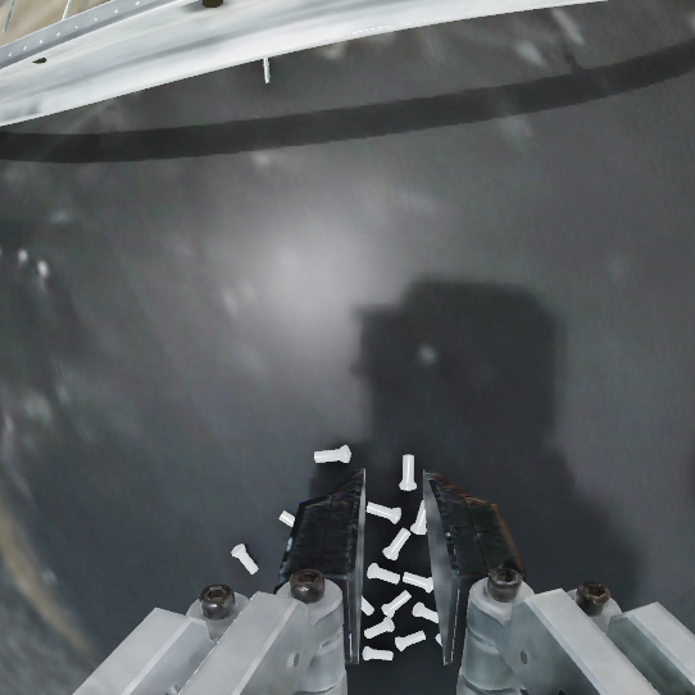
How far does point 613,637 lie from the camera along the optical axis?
5.0cm

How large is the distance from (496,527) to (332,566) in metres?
0.032

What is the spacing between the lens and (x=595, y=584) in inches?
2.39

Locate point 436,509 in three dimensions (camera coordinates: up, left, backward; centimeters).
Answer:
(-3.2, -1.8, -9.8)

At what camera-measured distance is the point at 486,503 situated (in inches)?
3.81

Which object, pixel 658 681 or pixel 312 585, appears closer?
pixel 658 681

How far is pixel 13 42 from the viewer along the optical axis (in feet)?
0.296

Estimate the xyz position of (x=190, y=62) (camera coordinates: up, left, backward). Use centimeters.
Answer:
(7.3, 3.8, -11.1)

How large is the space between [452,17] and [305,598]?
12.1 centimetres

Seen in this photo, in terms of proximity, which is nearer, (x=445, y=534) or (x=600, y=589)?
(x=600, y=589)

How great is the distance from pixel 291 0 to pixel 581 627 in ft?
0.423

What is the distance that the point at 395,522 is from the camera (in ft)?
0.561

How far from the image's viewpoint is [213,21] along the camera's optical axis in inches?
4.04

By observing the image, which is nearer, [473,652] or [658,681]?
[658,681]

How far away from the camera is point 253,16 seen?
10.2cm

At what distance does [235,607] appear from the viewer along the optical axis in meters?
0.063

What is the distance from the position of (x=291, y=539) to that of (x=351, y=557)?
13mm
